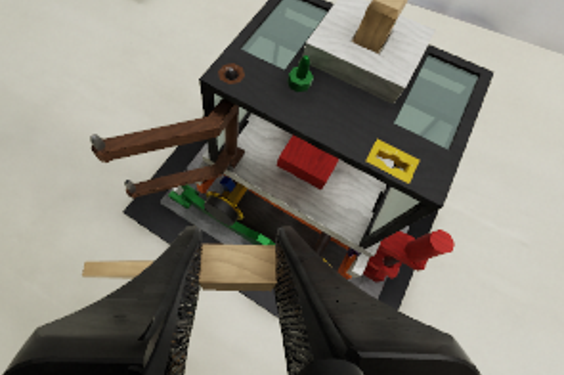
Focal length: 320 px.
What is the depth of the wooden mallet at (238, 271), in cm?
11.8
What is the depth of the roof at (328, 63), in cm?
19.0
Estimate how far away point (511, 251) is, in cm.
35.7
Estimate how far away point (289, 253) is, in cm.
9.5
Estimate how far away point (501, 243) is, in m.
0.360
